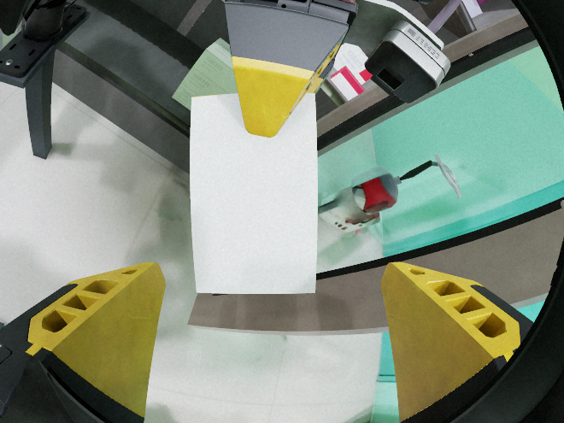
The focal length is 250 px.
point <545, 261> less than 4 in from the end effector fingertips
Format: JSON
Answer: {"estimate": false}
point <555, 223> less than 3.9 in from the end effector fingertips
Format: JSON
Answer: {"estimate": false}
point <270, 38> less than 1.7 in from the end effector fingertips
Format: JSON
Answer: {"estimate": false}
